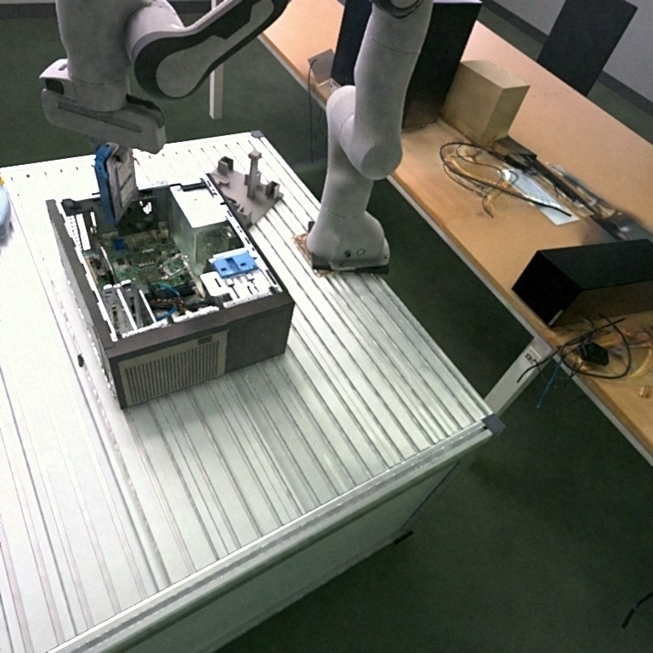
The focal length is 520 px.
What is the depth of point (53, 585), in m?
0.800
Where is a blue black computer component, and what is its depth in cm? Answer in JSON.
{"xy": [118, 179], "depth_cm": 97.8}
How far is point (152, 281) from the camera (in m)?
1.196
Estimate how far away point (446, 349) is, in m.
2.338
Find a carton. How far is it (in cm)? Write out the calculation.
Pixel: (477, 88)
Endpoints: (450, 88), (514, 119)
Apparent size = sqrt((514 - 450)**2 + (119 - 88)**2) = 71 px
Actual size ~ 26.7 cm
Depth = focal length * actual size / apparent size = 520 * 26.7 / 71 = 195.5 cm
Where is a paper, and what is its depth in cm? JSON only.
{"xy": [559, 218], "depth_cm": 180.2}
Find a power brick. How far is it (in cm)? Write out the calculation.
Pixel: (589, 351)
Endpoints: (579, 348), (608, 356)
Apparent size = sqrt((608 - 579)**2 + (356 - 348)**2) = 30 px
Actual size ~ 7.5 cm
Depth = focal length * actual size / apparent size = 520 * 7.5 / 30 = 130.0 cm
